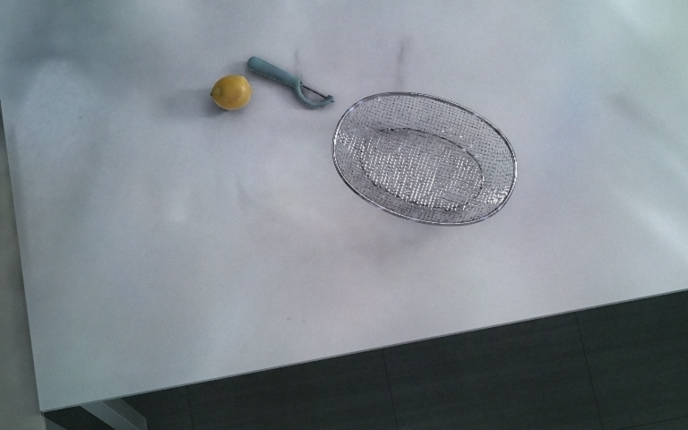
The yellow lemon located at (228, 94) is at a depth of two hundred twenty-four centimetres.
The scene depth at the spot at pixel (625, 128) is two hundred twenty-seven centimetres.
In this image, the depth of the green peeler located at (294, 81) is roughly two hundred twenty-eight centimetres.
The silver wire mesh basket located at (493, 126) appears at a camera distance of two hundred twenty-one centimetres.
The spot at pixel (426, 219) lies at roughly two hundred twenty centimetres from the camera.
